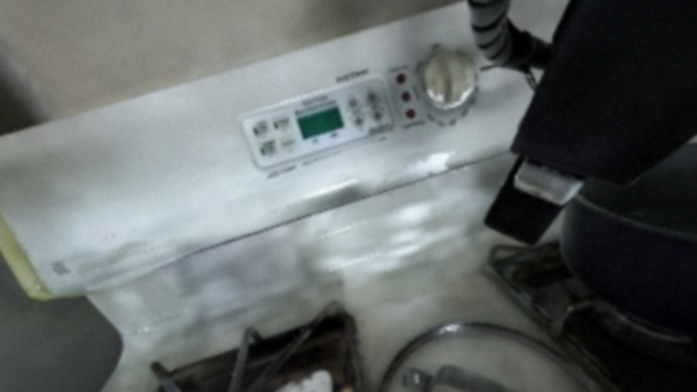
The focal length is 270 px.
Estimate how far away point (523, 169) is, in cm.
8.5
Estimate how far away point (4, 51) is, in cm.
37.0
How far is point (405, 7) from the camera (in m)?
0.444
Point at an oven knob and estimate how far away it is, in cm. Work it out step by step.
Pixel: (456, 79)
Opposite edges: (435, 105), (461, 54)
Size in pixels = sqrt((461 - 435)**2 + (105 - 54)**2) = 57 px
True size ~ 5.4 cm
Depth = focal length * true size / size in pixels = 270 * 5.4 / 57 = 25.6 cm
